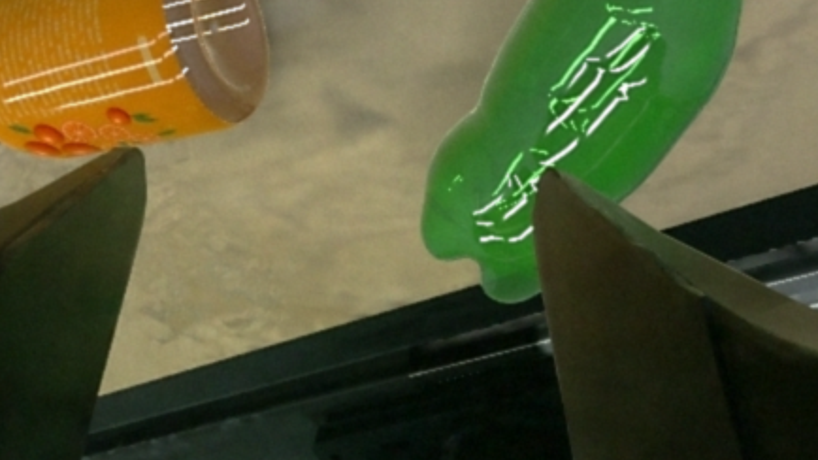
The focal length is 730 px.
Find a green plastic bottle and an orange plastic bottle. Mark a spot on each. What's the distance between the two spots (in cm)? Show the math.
Green plastic bottle: at (649, 42), depth ≈ 19.0 cm
Orange plastic bottle: at (49, 82), depth ≈ 21.8 cm
Gap in the image plane ≈ 16.8 cm
Depth gap = 21.8 - 19.0 = 2.8 cm
Straight-line distance = √(gap in the image plane² + depth gap²) = √(16.8² + 2.8²) = 17.0 cm
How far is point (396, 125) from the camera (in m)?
0.285
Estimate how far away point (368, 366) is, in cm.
37.8
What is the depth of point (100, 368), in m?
0.130
